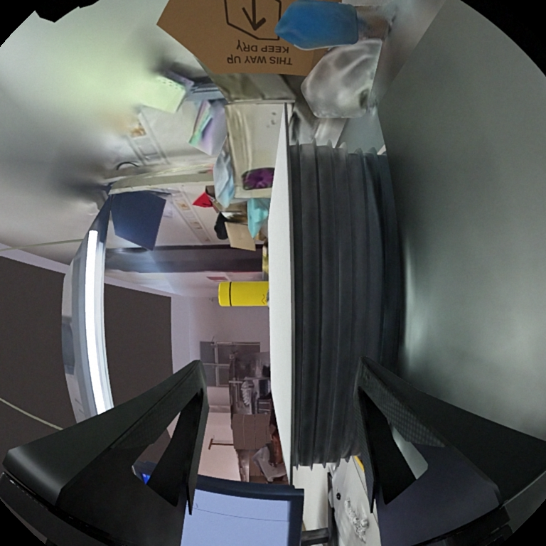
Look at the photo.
distance from the yellow bottle at x=242, y=296 to the white rectangular panel at x=287, y=237? No need to be exact.

In the real scene, the yellow bottle at x=242, y=296 and the white rectangular panel at x=287, y=237 are separated by 19 inches, point to point.

Give me the range from the camera to the yellow bottle at x=242, y=296. No need to be exact.

The distance from the camera to the yellow bottle at x=242, y=296 is 23 inches.

Camera distance of the white rectangular panel at x=287, y=237? No need to be exact.

The picture puts the white rectangular panel at x=287, y=237 at a depth of 4 inches.

Give me the range from the camera to pixel x=371, y=237. No need to be exact.

The camera is separated from pixel x=371, y=237 by 5 inches.

When you look at this photo, can you tell me which of the two, pixel x=384, y=223 or pixel x=170, y=463, is positioned farther away from the camera that took it?

Seen from the camera, of pixel x=384, y=223 and pixel x=170, y=463 the further one is pixel x=384, y=223.

